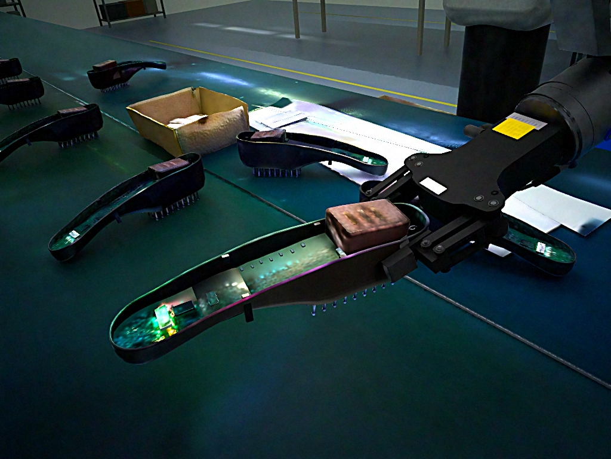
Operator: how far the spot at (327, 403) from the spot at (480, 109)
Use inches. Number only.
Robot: 24.7
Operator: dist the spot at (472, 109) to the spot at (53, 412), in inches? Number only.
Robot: 29.2
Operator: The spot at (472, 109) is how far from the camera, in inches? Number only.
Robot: 31.4
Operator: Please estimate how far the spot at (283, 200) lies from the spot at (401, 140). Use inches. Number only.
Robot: 9.4
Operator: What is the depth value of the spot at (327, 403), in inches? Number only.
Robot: 13.1
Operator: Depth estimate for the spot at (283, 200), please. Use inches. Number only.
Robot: 22.9
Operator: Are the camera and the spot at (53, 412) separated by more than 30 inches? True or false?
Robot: False
